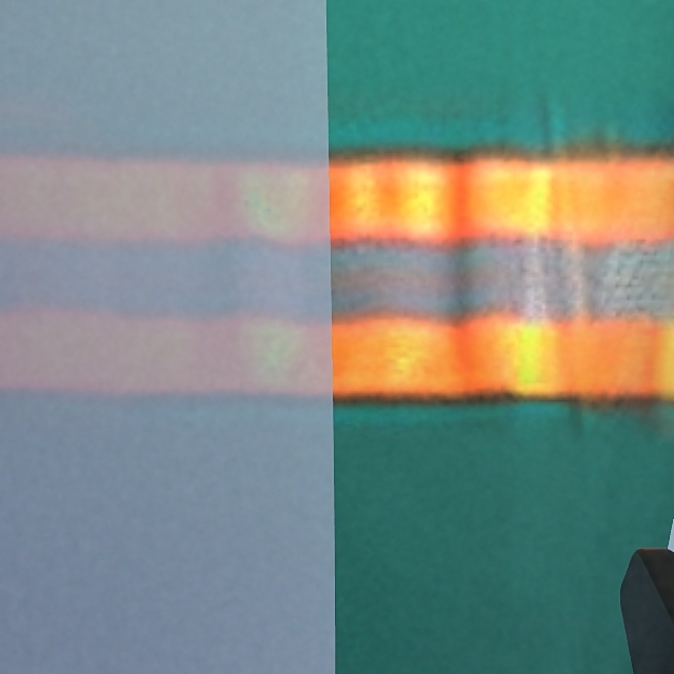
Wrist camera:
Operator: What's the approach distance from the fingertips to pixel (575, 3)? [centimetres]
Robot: Ignoring sideways offset, pixel (575, 3) is ahead of the fingertips along the approach axis by 9.9 cm.
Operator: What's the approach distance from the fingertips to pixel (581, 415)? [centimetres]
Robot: Ignoring sideways offset, pixel (581, 415) is ahead of the fingertips along the approach axis by 7.1 cm.
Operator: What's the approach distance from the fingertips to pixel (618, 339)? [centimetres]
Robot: Ignoring sideways offset, pixel (618, 339) is ahead of the fingertips along the approach axis by 7.7 cm.
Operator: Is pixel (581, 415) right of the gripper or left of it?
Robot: Relative to the gripper, pixel (581, 415) is on the right.
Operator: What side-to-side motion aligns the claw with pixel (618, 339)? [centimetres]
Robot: Measured sideways from the fingers, the position of pixel (618, 339) is 6.6 cm right.
